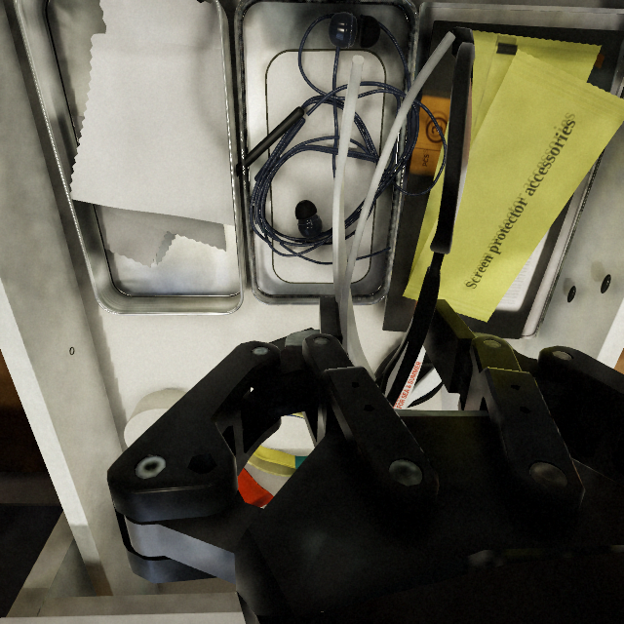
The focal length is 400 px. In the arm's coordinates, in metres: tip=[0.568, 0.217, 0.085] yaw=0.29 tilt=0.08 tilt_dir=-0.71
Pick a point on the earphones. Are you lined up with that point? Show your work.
Earphones: at (306, 218)
Going straight down, the gripper lands at: (353, 251)
Error right in the picture ≈ -0.029 m
Error up in the picture ≈ 0.022 m
Picture right, in the arm's axes = (cos(yaw), sin(yaw)) = (cos(0.29), sin(0.29)) = (0.958, 0.286)
Picture up, in the arm's axes = (-sin(yaw), cos(yaw)) = (-0.286, 0.958)
Move = error right × picture right + error up × picture up = -0.029 × (0.958, 0.286) + 0.022 × (-0.286, 0.958) = (-0.034, 0.013) m
Target = tip + move = (0.568, 0.217) + (-0.034, 0.013) = (0.534, 0.230) m
Length of the move = √((-0.034)² + 0.013²) = 0.036 m
Lined up (within 0.02 m)? 0.036 ≥ 0.02, so no
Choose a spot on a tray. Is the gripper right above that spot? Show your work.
Tray: at (531, 18)
Going straight down, the gripper lands at: (353, 251)
Error right in the picture ≈ 0.072 m
Error up in the picture ≈ 0.114 m
Picture right, in the arm's axes = (cos(yaw), sin(yaw)) = (cos(0.29), sin(0.29)) = (0.958, 0.286)
Picture up, in the arm's axes = (-sin(yaw), cos(yaw)) = (-0.286, 0.958)
Move = error right × picture right + error up × picture up = 0.072 × (0.958, 0.286) + 0.114 × (-0.286, 0.958) = (0.036, 0.130) m
Target = tip + move = (0.568, 0.217) + (0.036, 0.130) = (0.604, 0.347) m
Length of the move = √(0.036² + 0.130²) = 0.135 m
Lined up (within 0.02 m)? 0.135 ≥ 0.02, so no
